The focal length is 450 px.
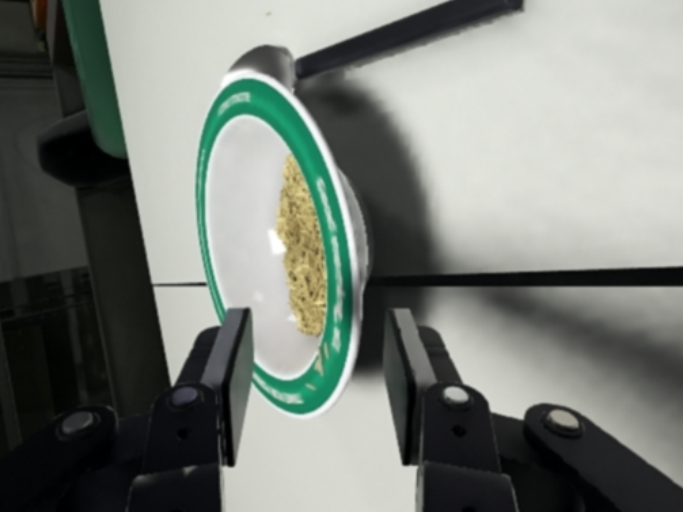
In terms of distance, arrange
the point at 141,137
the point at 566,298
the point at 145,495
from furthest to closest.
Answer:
the point at 141,137
the point at 566,298
the point at 145,495

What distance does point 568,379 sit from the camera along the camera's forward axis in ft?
0.506

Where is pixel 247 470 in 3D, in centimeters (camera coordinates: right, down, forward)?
(-9.0, 20.3, 43.7)

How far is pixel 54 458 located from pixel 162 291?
0.562 m

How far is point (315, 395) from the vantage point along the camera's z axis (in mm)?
196

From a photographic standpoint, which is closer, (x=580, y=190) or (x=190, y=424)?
(x=190, y=424)

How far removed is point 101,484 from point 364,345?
0.565ft

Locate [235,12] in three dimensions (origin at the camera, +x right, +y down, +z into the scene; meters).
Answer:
(-0.072, -0.165, 0.293)

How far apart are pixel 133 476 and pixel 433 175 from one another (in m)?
0.144

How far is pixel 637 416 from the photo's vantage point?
5.49 inches

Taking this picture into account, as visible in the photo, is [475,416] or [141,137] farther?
[141,137]

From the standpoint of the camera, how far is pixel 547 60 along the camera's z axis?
0.452 ft

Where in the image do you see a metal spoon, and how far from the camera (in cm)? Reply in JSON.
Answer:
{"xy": [497, 4], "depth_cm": 13.7}

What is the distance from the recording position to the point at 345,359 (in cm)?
17.2

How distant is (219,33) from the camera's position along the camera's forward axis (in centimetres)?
31.8

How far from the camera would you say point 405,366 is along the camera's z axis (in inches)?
4.06

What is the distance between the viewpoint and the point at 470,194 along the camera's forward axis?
0.559 ft

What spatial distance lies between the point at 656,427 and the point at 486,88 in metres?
0.115
